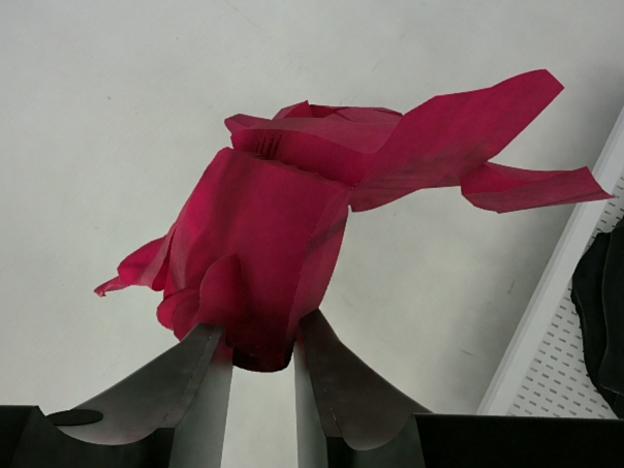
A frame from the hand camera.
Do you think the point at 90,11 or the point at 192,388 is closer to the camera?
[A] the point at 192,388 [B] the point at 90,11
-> A
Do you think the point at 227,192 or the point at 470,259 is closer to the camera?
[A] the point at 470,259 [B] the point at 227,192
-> B
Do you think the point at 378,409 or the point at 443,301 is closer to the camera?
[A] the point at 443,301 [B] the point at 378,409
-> B
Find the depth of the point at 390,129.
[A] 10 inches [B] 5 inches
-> B
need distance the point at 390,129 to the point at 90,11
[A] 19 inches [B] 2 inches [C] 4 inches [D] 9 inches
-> A
